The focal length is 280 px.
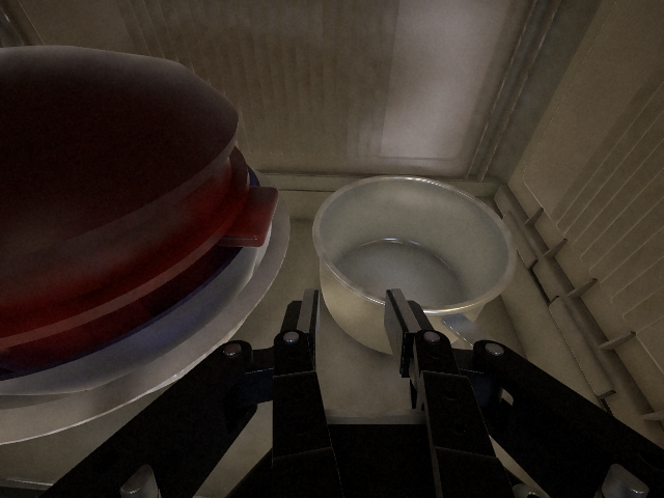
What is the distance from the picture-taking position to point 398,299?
0.130m

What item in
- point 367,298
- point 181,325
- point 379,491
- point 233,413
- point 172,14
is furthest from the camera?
point 172,14

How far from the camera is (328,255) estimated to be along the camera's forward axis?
27.3cm

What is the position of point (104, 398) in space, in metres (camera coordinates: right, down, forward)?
(-0.100, 0.066, 0.124)

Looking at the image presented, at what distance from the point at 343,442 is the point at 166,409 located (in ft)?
0.148

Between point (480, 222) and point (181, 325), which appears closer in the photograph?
point (181, 325)

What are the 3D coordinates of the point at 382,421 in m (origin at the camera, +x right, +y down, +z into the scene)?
(0.013, 0.043, 0.071)

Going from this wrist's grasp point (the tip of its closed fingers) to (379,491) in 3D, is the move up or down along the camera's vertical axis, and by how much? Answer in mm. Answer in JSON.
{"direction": "down", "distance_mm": 18}

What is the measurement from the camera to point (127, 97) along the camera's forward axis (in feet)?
0.383

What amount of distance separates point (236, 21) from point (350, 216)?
17.8cm

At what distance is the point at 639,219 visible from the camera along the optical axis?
0.155 m

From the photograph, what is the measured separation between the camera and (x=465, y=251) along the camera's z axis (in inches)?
10.29

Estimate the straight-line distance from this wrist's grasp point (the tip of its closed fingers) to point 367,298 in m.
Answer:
0.025

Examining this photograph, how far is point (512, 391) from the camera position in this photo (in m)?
0.081

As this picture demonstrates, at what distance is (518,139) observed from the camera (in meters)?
0.266

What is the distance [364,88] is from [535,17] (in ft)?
0.425

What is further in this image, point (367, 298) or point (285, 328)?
point (367, 298)

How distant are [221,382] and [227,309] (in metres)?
0.080

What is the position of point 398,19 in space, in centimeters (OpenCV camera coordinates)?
(4.9, -17.0, 20.9)

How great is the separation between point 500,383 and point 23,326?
0.169m

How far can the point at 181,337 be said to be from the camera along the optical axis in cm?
15.2

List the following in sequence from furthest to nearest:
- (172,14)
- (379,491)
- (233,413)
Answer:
(172,14), (233,413), (379,491)

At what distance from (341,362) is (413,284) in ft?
0.332

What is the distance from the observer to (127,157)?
0.104 meters

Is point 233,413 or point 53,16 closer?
point 233,413

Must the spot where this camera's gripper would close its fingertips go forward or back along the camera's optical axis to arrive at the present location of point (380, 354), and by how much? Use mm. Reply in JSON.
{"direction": "forward", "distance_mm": 80}

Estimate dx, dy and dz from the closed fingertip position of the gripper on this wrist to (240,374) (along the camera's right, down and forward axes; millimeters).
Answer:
(-39, 9, -58)
